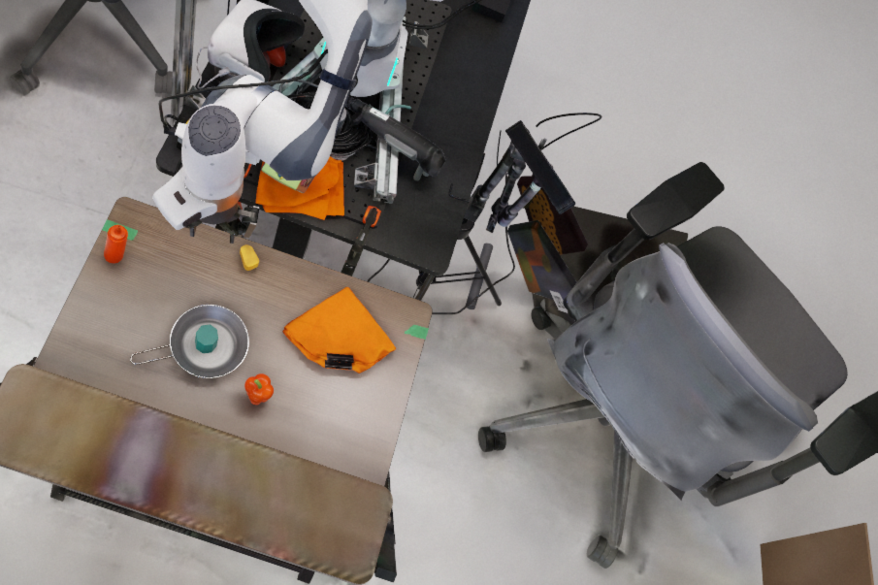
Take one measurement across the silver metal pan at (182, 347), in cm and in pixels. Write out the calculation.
Real span ≈ 12.2 cm
Edge pixels: (185, 371), (198, 305)
Span in the image = √((198 − 185)² + (371 − 305)²) = 67 px
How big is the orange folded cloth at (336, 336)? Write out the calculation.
Real span ≈ 14.9 cm
Edge pixels: (314, 306), (363, 371)
Span in the image = √((363 − 314)² + (371 − 306)²) = 81 px
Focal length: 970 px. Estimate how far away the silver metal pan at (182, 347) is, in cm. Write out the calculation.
Depth = focal length × real span ÷ span in the image = 970 × 12.2 ÷ 67 = 176.6 cm
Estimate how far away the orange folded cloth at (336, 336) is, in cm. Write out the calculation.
Depth = focal length × real span ÷ span in the image = 970 × 14.9 ÷ 81 = 178.4 cm
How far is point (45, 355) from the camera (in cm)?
163.8
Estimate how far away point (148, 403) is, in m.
1.638
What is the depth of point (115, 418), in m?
1.485
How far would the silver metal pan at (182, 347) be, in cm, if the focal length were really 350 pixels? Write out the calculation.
Depth = focal length × real span ÷ span in the image = 350 × 12.2 ÷ 67 = 63.7 cm
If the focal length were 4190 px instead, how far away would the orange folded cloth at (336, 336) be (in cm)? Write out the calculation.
Depth = focal length × real span ÷ span in the image = 4190 × 14.9 ÷ 81 = 770.8 cm
